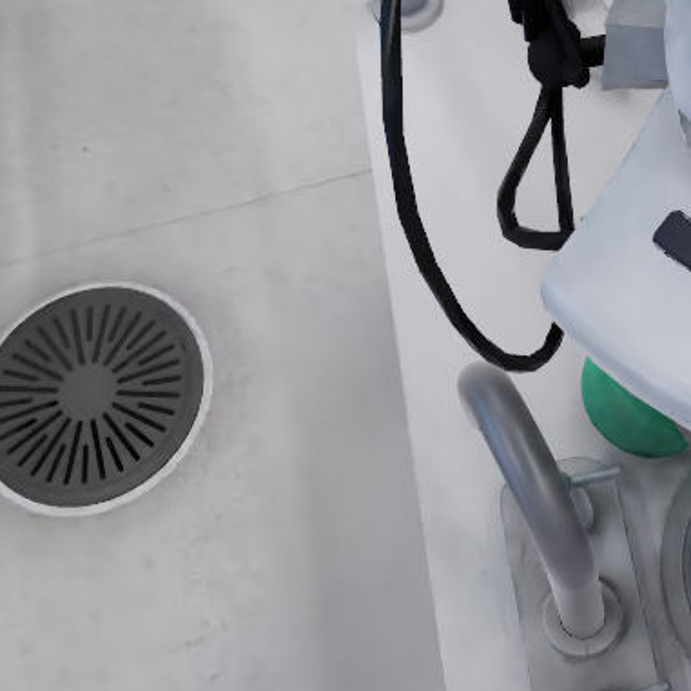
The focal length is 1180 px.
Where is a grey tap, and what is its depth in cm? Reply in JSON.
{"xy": [534, 459], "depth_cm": 41.7}
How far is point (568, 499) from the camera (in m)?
0.421
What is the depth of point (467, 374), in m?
0.449
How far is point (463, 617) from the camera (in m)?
0.561
